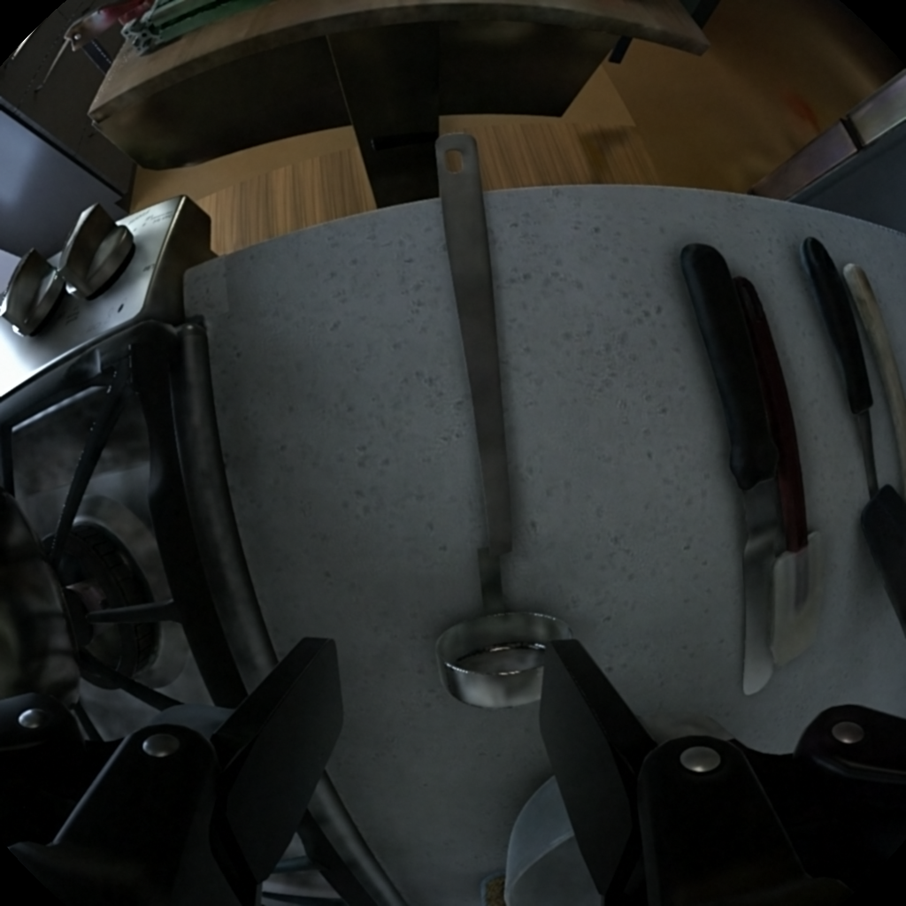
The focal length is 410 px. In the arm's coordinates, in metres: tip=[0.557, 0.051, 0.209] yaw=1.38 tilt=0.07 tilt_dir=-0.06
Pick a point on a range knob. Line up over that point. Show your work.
Range knob: at (37, 302)
Spot straight below the gripper: (444, 543)
Error right in the image: about -0.255 m
Error up in the image: about 0.137 m
Image right, in the arm's axes = (cos(yaw), sin(yaw)) = (cos(1.38), sin(1.38)) = (0.190, 0.982)
Image up, in the arm's axes = (-sin(yaw), cos(yaw)) = (-0.982, 0.190)
Move = error right * image right + error up * image up = -0.255 * (0.190, 0.982) + 0.137 * (-0.982, 0.190) = (-0.183, -0.224) m
Goal = tip + move = (0.557, 0.051) + (-0.183, -0.224) = (0.374, -0.173) m
Distance to move = sqrt((-0.183)^2 + (-0.224)^2) = 0.289 m
Lined up before moving (within 0.02 m)? 0.289 >= 0.02, so no
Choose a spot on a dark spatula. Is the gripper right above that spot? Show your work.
Dark spatula: at (837, 314)
Spot straight below the gripper: (444, 543)
Error right in the image: about 0.247 m
Error up in the image: about 0.129 m
Image right, in the arm's axes = (cos(yaw), sin(yaw)) = (cos(1.38), sin(1.38)) = (0.190, 0.982)
Image up, in the arm's axes = (-sin(yaw), cos(yaw)) = (-0.982, 0.190)
Move = error right * image right + error up * image up = 0.247 * (0.190, 0.982) + 0.129 * (-0.982, 0.190) = (-0.080, 0.267) m
Goal = tip + move = (0.557, 0.051) + (-0.080, 0.267) = (0.477, 0.318) m
Distance to move = sqrt((-0.080)^2 + 0.267^2) = 0.279 m
Lined up (within 0.02 m)? 0.279 >= 0.02, so no
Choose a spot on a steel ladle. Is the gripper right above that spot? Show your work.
Steel ladle: at (475, 674)
Spot straight below the gripper: (444, 543)
Error right in the image: about 0.011 m
Error up in the image: about -0.037 m
Image right, in the arm's axes = (cos(yaw), sin(yaw)) = (cos(1.38), sin(1.38)) = (0.190, 0.982)
Image up, in the arm's axes = (-sin(yaw), cos(yaw)) = (-0.982, 0.190)
Move = error right * image right + error up * image up = 0.011 * (0.190, 0.982) + (-0.037) * (-0.982, 0.190) = (0.038, 0.004) m
Goal = tip + move = (0.557, 0.051) + (0.038, 0.004) = (0.595, 0.055) m
Distance to move = sqrt(0.038^2 + 0.004^2) = 0.038 m
Lined up (within 0.02 m)? 0.038 >= 0.02, so no
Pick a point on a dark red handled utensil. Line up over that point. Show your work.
Dark red handled utensil: at (793, 633)
Spot straight below the gripper: (444, 543)
Error right in the image: about 0.230 m
Error up in the image: about -0.078 m
Image right, in the arm's axes = (cos(yaw), sin(yaw)) = (cos(1.38), sin(1.38)) = (0.190, 0.982)
Image up, in the arm's axes = (-sin(yaw), cos(yaw)) = (-0.982, 0.190)
Move = error right * image right + error up * image up = 0.230 * (0.190, 0.982) + (-0.078) * (-0.982, 0.190) = (0.120, 0.211) m
Goal = tip + move = (0.557, 0.051) + (0.120, 0.211) = (0.677, 0.262) m
Distance to move = sqrt(0.120^2 + 0.211^2) = 0.243 m
Lined up before moving (within 0.02 m)? 0.243 >= 0.02, so no
